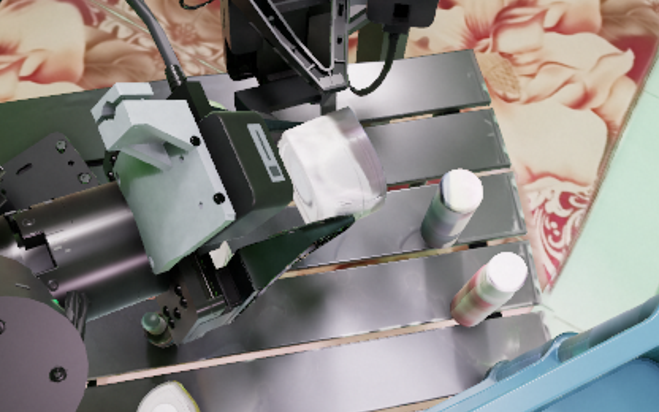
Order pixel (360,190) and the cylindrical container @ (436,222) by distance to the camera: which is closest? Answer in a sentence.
Checking pixel (360,190) against the cylindrical container @ (436,222), the one with less depth is pixel (360,190).

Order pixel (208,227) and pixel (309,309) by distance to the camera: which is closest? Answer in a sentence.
Checking pixel (208,227) against pixel (309,309), the one with less depth is pixel (208,227).

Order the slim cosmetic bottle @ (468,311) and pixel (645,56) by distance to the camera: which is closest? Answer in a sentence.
Checking the slim cosmetic bottle @ (468,311) against pixel (645,56), the one with less depth is the slim cosmetic bottle @ (468,311).

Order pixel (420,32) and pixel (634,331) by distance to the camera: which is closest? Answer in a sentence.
Checking pixel (420,32) against pixel (634,331), the one with less depth is pixel (634,331).

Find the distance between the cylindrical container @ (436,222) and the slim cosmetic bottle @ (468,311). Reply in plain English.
Straight-line distance, the cylindrical container @ (436,222) to the slim cosmetic bottle @ (468,311): 7.4 centimetres.

